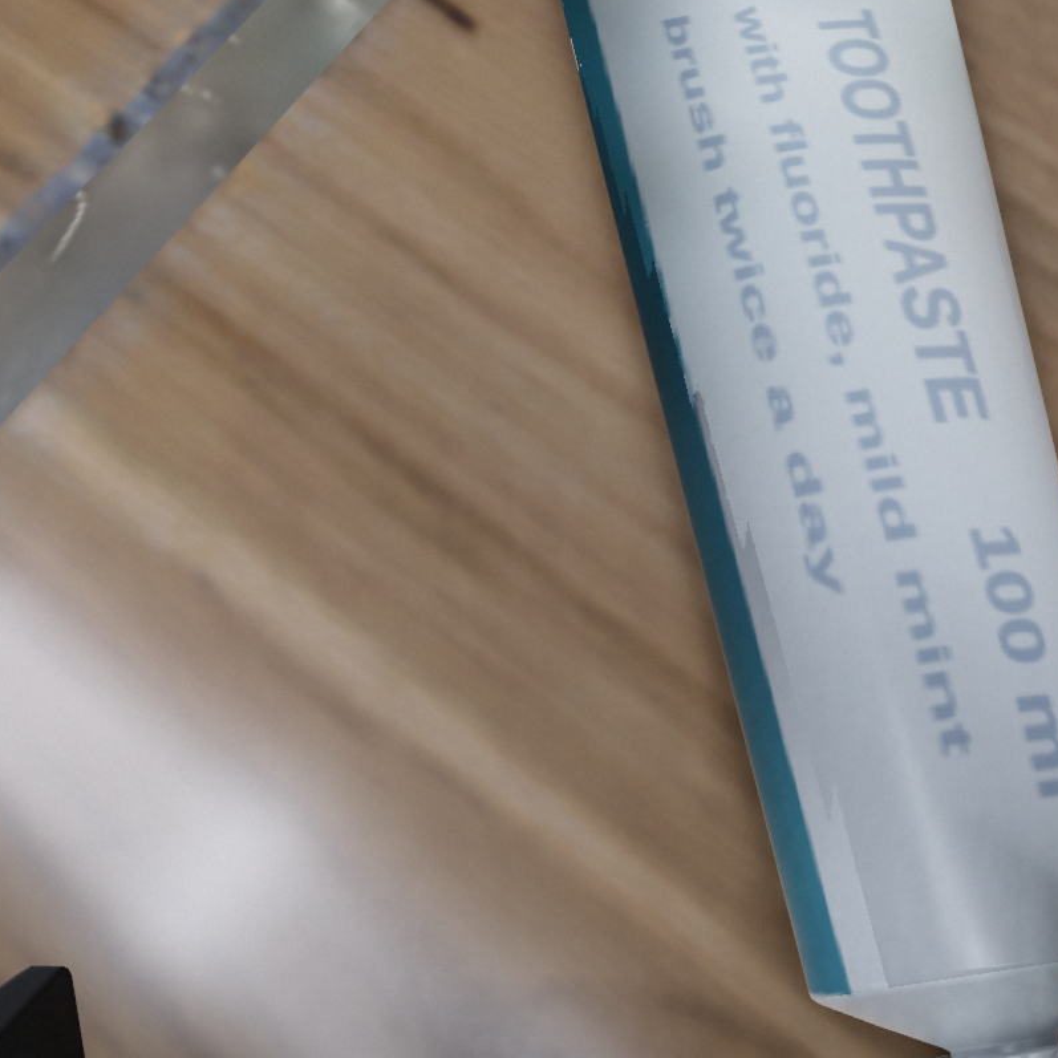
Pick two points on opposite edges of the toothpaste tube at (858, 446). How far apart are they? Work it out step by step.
Actual size ≈ 4.4 cm
Opposite edges: (681, 488), (1044, 403)
Size in pixels = √((1044 - 681)² + (488 - 403)²) = 373 px
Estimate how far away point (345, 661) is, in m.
0.182
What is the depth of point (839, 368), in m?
0.165
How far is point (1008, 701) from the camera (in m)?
0.146
